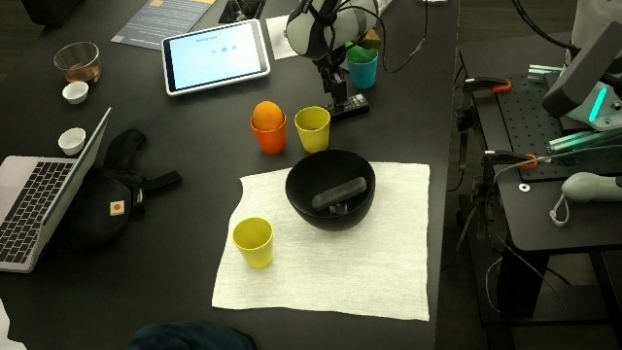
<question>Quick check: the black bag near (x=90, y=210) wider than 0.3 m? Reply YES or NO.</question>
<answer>NO</answer>
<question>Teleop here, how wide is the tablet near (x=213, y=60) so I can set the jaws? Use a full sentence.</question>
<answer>Edge to edge, the tablet near (x=213, y=60) spans about 0.26 m.</answer>
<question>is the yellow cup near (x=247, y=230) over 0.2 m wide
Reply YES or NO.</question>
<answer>NO</answer>
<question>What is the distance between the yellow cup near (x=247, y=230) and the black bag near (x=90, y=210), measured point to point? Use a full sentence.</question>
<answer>The estimated distance from the black bag near (x=90, y=210) to the yellow cup near (x=247, y=230) is 0.36 m.</answer>
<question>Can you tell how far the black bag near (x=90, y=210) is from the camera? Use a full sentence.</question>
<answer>Seen from the camera, the black bag near (x=90, y=210) lies at a depth of 1.35 m.</answer>
